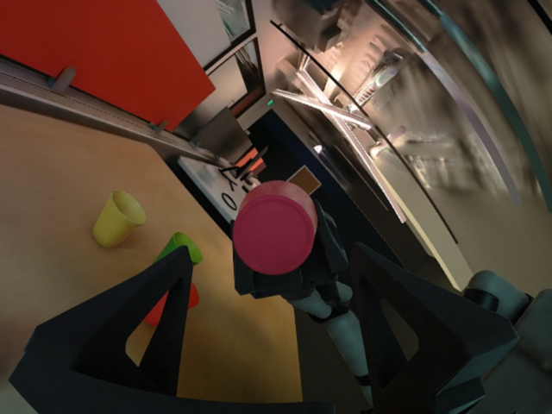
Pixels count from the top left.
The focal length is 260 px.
100 millimetres of clearance, enough for the pinkish-red plastic cup located at [290, 219]? Format: JSON Answer: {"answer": true}
Of the yellow plastic cup located at [124, 206] and the pinkish-red plastic cup located at [290, 219], which is a longer way from the camera? Format: JSON Answer: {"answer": "yellow plastic cup"}
For the log: distance between the pinkish-red plastic cup located at [290, 219] and the yellow plastic cup located at [124, 206]? In millimetres, please. Format: JSON Answer: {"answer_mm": 380}
